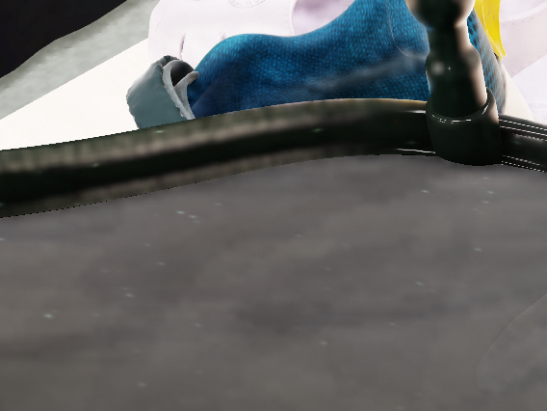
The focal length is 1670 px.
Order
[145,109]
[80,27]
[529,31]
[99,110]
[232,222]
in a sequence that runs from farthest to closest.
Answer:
[80,27] → [99,110] → [529,31] → [145,109] → [232,222]

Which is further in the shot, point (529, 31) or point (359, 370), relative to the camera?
point (529, 31)

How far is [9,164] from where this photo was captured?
0.32m

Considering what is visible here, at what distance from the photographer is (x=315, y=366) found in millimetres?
281

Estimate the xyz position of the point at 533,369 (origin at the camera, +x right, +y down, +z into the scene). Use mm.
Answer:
(46, 29, 295)

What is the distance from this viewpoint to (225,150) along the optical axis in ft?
1.17

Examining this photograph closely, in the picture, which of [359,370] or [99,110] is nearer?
[359,370]

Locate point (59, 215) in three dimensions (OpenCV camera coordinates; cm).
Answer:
(-4.1, 0.2, 32.1)

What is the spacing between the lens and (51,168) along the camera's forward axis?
323 mm

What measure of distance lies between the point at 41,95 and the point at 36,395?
1.55 metres

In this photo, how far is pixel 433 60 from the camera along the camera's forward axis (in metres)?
0.37

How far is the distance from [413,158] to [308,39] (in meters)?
0.10

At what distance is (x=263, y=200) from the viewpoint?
345mm

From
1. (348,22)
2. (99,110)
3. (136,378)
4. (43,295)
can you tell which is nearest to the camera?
(136,378)

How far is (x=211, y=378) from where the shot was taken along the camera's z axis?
0.27m

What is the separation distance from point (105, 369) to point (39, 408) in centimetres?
1.7

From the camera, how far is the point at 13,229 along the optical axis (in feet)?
1.02

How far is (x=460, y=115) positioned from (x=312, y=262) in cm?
7.3

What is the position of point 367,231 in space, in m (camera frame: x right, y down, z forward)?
(0.019, 0.005, 0.338)

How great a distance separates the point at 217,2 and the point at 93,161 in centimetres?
25.2

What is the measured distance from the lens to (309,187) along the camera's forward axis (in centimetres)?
35.6

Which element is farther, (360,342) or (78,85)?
(78,85)

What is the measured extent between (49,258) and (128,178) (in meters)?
0.04
